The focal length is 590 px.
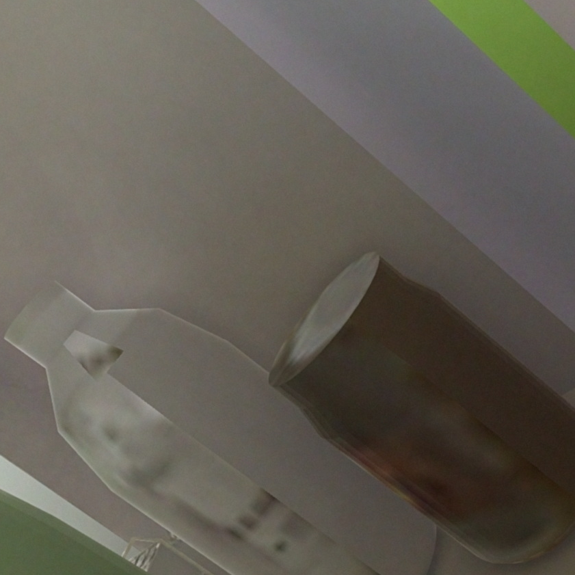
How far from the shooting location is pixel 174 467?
10.29 inches

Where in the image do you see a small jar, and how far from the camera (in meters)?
(537, 461), 0.224 meters

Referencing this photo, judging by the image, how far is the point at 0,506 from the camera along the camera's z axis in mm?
134

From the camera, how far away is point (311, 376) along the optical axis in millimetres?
220

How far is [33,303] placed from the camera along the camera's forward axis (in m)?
0.275

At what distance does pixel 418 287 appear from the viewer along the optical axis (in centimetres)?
23.7

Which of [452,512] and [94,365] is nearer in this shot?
[452,512]

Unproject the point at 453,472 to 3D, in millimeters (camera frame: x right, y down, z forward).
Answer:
(63, 70, 222)

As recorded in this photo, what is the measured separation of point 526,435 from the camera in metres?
0.224

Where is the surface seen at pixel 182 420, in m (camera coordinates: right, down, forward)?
(-0.046, 0.058, 0.260)

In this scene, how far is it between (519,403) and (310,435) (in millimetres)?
101

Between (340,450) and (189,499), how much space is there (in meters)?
0.075

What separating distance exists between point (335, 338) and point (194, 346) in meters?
0.089

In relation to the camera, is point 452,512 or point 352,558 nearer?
point 452,512

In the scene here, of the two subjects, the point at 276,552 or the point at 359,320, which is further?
the point at 276,552

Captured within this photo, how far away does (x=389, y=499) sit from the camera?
11.39 inches

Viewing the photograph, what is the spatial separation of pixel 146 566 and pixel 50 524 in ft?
1.017

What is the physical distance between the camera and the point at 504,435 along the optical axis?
0.222m
